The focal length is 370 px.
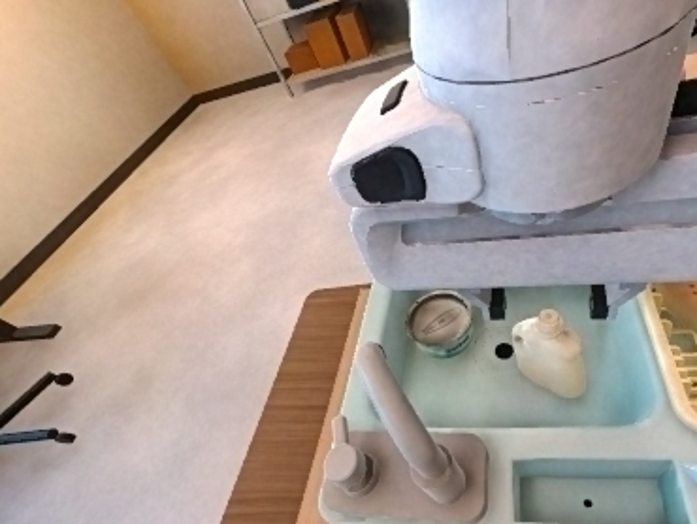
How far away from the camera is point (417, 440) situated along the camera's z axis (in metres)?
0.160

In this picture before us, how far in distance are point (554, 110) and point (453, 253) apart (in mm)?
97

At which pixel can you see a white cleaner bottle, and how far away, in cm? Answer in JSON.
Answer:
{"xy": [541, 340], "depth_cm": 23.1}

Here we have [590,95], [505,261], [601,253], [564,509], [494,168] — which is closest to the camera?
[590,95]

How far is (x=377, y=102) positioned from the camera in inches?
6.77

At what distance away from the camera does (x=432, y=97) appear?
128mm

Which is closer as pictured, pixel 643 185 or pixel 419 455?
pixel 643 185

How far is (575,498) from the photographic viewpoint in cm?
20.0

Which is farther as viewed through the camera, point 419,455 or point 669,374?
point 669,374

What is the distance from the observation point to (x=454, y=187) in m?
0.136

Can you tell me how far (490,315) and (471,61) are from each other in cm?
16.8

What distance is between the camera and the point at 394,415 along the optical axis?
0.166 meters

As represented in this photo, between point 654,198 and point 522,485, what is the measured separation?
0.676 feet

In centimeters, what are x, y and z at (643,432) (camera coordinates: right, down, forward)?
(18.1, 10.4, 17.9)

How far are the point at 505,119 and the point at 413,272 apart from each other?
0.113 metres

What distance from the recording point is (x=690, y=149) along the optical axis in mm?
115

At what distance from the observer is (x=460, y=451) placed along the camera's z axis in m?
0.214

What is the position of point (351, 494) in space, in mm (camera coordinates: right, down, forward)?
(4, 150, 224)
